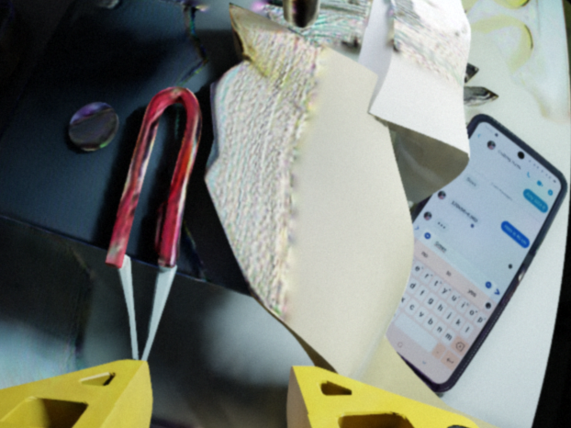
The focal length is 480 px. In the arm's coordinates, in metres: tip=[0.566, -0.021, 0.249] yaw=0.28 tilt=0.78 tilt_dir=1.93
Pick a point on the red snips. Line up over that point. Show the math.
Red snips: at (163, 228)
Spot straight below the gripper: (257, 371)
Error right in the image ≈ -0.026 m
Error up in the image ≈ 0.048 m
Image right, in the arm's axes = (cos(yaw), sin(yaw)) = (cos(0.28), sin(0.28)) = (0.961, 0.276)
Image up, in the arm's axes = (-sin(yaw), cos(yaw)) = (-0.276, 0.961)
Move = error right * image right + error up * image up = -0.026 * (0.961, 0.276) + 0.048 * (-0.276, 0.961) = (-0.038, 0.039) m
Goal = tip + move = (0.566, -0.021) + (-0.038, 0.039) = (0.528, 0.018) m
Distance to move = sqrt((-0.038)^2 + 0.039^2) = 0.054 m
Lined up to begin with (within 0.02 m)? 0.054 >= 0.02, so no
